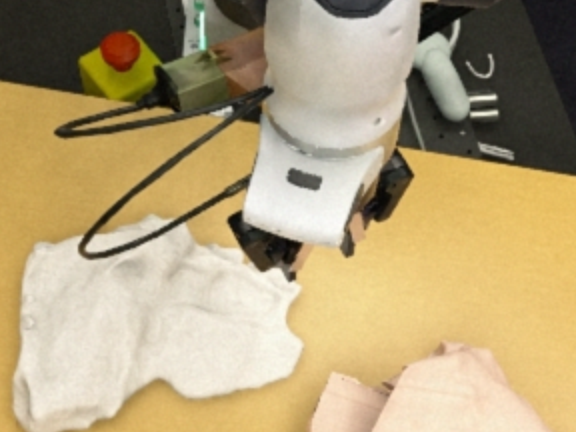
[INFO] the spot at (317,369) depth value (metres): 1.084
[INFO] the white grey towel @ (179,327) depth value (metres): 1.079
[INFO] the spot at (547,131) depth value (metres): 1.337
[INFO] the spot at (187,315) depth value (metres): 1.084
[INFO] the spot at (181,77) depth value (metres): 0.796
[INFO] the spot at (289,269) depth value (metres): 0.907
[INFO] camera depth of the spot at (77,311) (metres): 1.060
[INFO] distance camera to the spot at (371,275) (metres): 1.136
